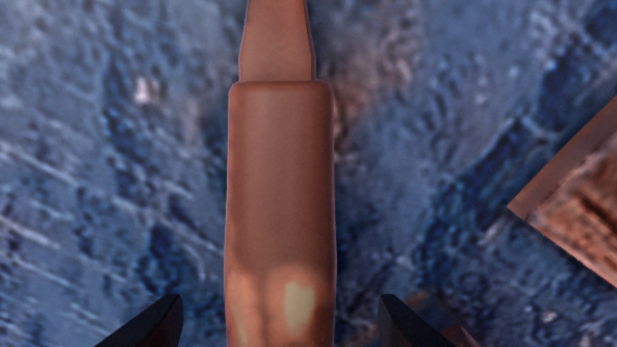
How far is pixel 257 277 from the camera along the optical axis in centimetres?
9.6

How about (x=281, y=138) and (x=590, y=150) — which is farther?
(x=590, y=150)

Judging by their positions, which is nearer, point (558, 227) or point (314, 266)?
point (314, 266)

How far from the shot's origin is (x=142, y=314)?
9.5cm

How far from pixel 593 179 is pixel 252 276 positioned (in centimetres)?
10.2

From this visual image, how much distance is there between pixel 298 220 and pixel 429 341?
0.132ft

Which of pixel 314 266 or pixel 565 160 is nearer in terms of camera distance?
pixel 314 266

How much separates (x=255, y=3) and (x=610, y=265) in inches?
5.30

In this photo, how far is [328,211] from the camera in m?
0.099

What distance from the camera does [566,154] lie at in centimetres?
11.9

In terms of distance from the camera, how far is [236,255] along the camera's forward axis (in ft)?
0.320

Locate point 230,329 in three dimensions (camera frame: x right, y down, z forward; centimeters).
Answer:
(-2.2, 4.4, 10.5)

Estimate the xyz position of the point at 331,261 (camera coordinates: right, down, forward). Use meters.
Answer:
(0.006, 0.024, 0.103)

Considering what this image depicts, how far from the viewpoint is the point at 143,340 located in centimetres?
8.5

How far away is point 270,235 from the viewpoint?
0.093 m

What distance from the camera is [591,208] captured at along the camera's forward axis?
11.7 centimetres

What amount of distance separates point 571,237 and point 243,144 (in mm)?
105

